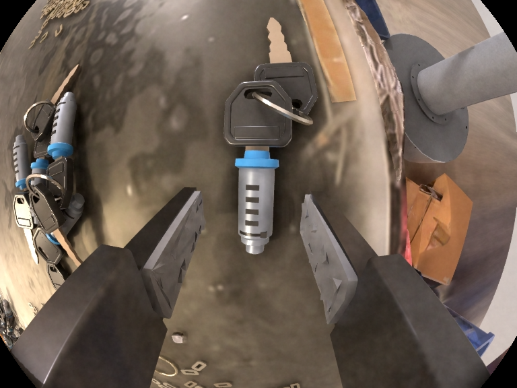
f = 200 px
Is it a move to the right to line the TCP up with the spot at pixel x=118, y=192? No
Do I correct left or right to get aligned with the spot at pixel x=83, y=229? left
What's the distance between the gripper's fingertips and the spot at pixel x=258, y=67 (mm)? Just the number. 56
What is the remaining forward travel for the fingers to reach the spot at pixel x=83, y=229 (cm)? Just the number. 0.6
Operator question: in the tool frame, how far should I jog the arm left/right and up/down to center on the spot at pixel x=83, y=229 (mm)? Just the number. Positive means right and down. (-93, 17)
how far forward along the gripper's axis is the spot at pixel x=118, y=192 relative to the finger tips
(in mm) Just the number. 12
